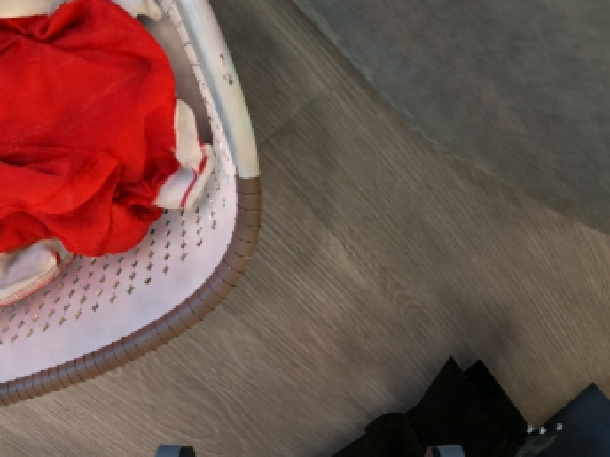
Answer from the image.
**For this image, determine the depth of pixel x=504, y=158. (Unit: centimeters) Roughly is fine. Reply in plain English.**
Somewhere near 17 cm.

**Check whether the distance from the camera to pixel x=227, y=245 exceeds 10 cm.**
Yes.

**Which of the two, pixel x=555, y=275 or pixel x=502, y=73, is further from the camera? Reply in plain English.**
Pixel x=555, y=275 sits farther back.

**For this image, determine the depth of pixel x=594, y=240. (Unit: centimeters) Roughly is fine. Reply in plain English.**
Maybe 46 cm.

**Distance, pixel x=227, y=245 to pixel x=541, y=241? (Unit: centimeters) Roughly is fine. Reply in plain English.**
Somewhere around 32 cm.

**Kindly provide the distance between pixel x=504, y=158 and pixel x=555, y=275. (Unit: centimeters) Roughly is fine. Reply in plain English.**
Looks like 34 cm.

**Quick one: depth of pixel x=541, y=241? (Unit: centimeters) Roughly is fine. Reply in plain English.**
I'd estimate 45 cm.

**Find the distance between pixel x=594, y=240 and pixel x=293, y=287. (Unit: centimeters) Roughly is fine. Reply in plain English.**
Roughly 29 cm in a straight line.

